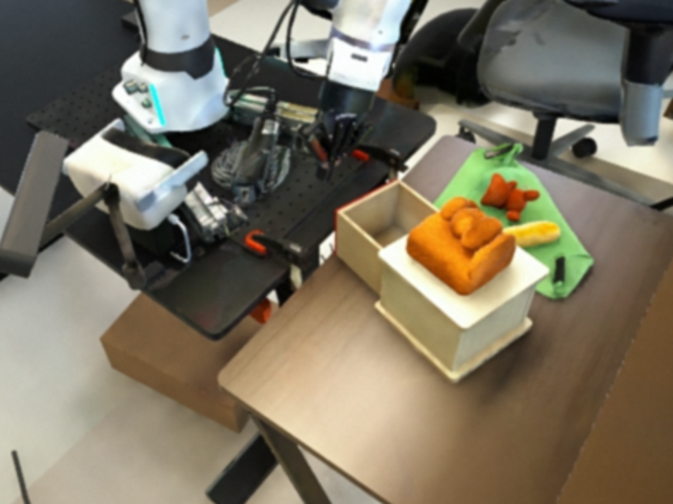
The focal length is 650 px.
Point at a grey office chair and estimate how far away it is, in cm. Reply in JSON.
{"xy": [565, 34], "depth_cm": 172.4}
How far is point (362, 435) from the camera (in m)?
0.770
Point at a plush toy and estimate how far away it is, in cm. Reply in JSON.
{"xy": [511, 197], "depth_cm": 99.7}
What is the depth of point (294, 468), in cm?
86.8
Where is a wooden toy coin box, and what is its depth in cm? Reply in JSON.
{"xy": [466, 338], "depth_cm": 77.7}
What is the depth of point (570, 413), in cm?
77.5
